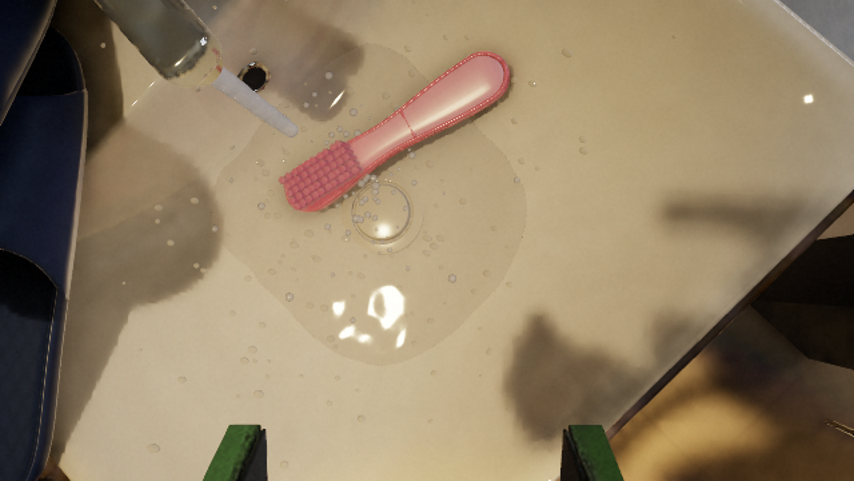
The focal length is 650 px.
Question: Would moving the gripper 20 cm in its pointing direction leave it still before the pink scrub brush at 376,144?
Answer: yes

Question: To aim at the pink scrub brush, where should the TCP go, across and up or down? Roughly is fine.
Answer: left 3 cm, up 2 cm

Question: Please report the left/right offset of the point at 390,132 from the gripper. Roughly is fine.
Answer: left 2 cm

Question: How do I get my jaws over to the point at 763,78? Need all three directions. Roughly is fine.
Answer: right 18 cm, up 7 cm, forward 22 cm

